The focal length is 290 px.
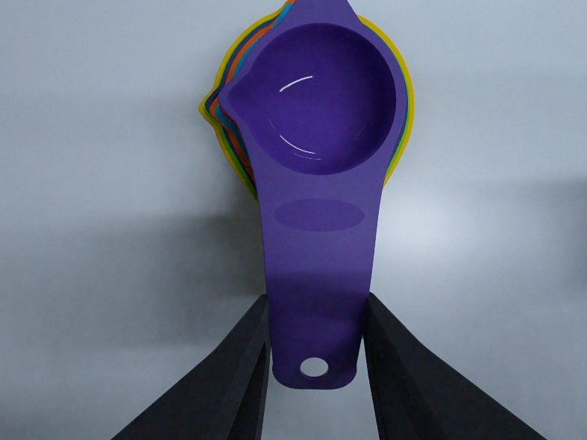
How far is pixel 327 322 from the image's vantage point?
0.100 meters

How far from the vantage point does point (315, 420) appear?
0.617ft

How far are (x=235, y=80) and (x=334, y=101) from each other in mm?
37

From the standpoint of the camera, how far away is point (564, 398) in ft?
0.603

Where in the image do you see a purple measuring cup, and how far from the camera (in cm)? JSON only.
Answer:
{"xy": [318, 169], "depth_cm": 10.4}

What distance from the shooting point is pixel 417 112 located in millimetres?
169

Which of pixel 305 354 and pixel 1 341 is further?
pixel 1 341

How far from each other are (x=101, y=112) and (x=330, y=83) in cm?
14.2

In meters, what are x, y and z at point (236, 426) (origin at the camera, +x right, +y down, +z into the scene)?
(-0.015, 0.054, 0.084)

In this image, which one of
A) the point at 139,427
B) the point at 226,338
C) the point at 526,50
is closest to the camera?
the point at 139,427

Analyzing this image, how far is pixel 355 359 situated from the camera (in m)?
0.105

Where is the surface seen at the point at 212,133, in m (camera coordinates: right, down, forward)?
(-0.047, -0.052, 0.173)

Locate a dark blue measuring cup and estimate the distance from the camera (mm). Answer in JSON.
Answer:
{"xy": [238, 48], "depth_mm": 112}

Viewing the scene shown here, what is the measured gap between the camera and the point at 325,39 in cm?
9.6

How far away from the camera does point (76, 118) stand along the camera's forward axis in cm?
17.4

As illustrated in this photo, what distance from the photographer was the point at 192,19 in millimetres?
167

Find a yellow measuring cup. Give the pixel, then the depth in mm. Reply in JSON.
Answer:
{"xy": [201, 112], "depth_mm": 119}

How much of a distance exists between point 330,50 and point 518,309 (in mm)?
188

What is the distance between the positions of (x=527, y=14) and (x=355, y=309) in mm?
208

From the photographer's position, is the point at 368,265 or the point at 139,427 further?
the point at 368,265
